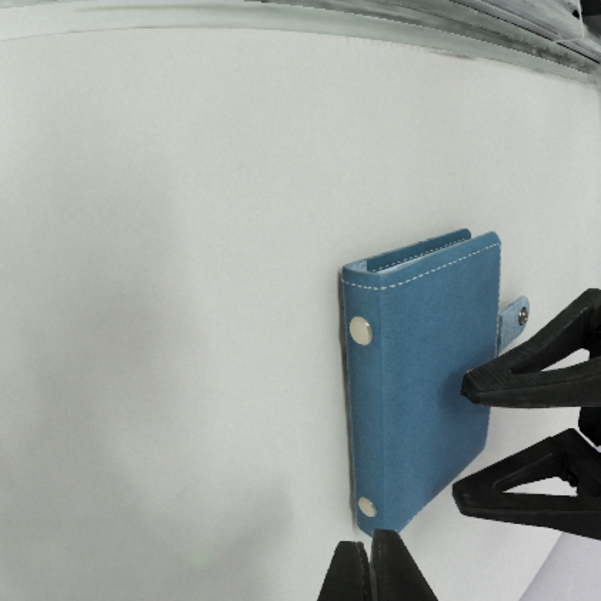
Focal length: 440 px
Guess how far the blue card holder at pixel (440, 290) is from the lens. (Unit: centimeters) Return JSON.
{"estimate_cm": 13.3}

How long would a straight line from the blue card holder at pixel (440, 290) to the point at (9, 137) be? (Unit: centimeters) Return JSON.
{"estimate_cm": 12.2}

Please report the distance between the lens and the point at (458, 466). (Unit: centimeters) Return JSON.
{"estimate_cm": 17.1}

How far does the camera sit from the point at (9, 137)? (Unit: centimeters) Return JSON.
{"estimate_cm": 6.7}

